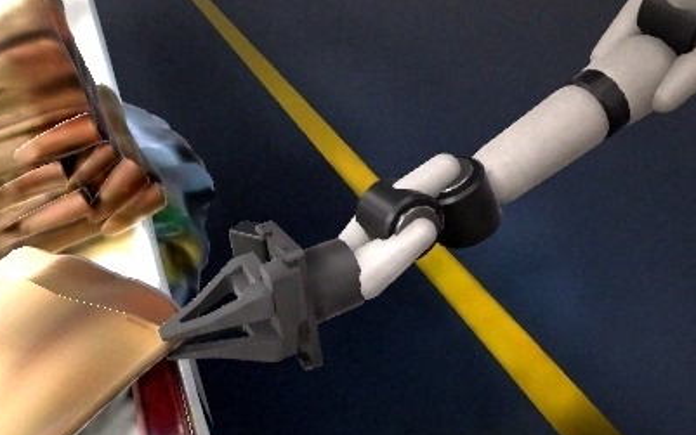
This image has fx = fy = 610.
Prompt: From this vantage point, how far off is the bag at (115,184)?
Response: 61.6 cm

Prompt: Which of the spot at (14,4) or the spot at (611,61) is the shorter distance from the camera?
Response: the spot at (611,61)

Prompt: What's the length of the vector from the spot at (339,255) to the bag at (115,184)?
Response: 27.1 cm

